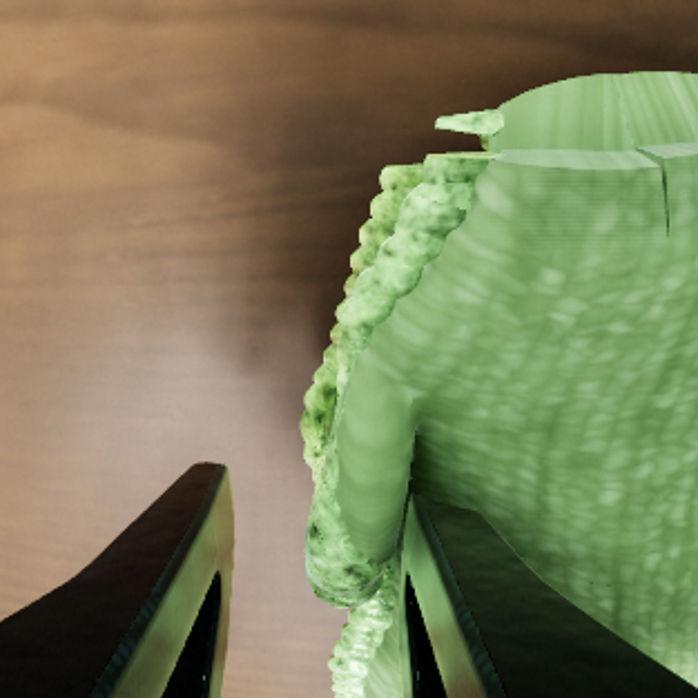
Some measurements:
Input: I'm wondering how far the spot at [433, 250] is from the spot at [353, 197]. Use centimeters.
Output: 4.2
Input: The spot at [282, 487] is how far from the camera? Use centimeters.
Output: 12.3
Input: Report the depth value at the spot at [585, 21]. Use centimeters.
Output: 9.5
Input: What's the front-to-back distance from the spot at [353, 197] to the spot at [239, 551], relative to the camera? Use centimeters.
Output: 2.2
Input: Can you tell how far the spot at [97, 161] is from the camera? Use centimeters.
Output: 10.8
